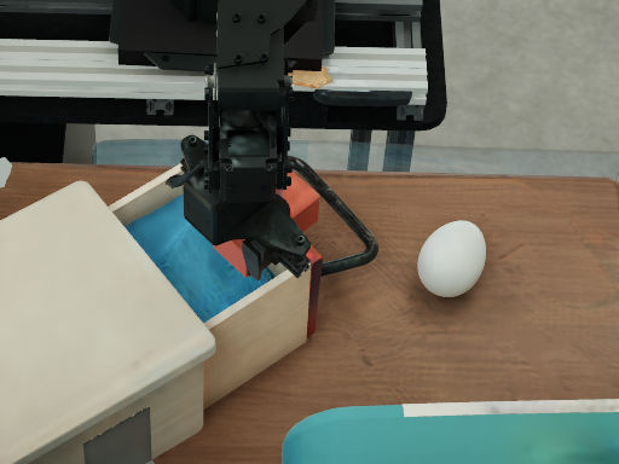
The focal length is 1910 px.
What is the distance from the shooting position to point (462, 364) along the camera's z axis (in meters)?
1.233

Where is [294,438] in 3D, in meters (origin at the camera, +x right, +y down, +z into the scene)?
(-0.008, 0.112, 1.042)

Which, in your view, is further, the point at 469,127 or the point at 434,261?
the point at 469,127

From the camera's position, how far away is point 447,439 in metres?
1.024

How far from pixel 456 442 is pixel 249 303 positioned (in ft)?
0.609

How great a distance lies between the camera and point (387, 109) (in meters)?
1.404

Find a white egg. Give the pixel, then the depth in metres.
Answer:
(441, 254), 1.235 metres

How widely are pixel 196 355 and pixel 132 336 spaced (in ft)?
0.130

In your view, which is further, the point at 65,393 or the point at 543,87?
the point at 543,87

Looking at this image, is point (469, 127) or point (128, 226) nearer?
point (128, 226)

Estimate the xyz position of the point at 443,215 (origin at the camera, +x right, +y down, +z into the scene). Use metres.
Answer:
(0.091, -0.011, 1.305)

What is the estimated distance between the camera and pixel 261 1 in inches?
38.89

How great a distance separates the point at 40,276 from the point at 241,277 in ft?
0.448

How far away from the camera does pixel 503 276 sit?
4.190 feet

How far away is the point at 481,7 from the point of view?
91.98 inches

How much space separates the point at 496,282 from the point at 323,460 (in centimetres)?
29.3

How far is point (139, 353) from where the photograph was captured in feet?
3.630

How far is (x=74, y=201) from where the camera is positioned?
1171mm
